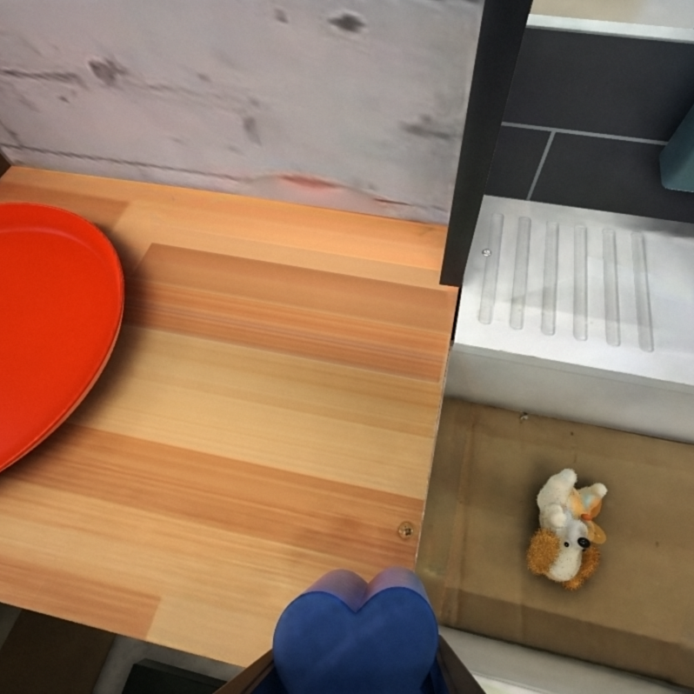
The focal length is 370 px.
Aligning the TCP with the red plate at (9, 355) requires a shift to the left.
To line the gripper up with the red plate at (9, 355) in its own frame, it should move 8.1 in to the left and 1.5 in up.
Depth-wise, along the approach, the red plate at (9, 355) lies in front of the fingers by 4.9 in.
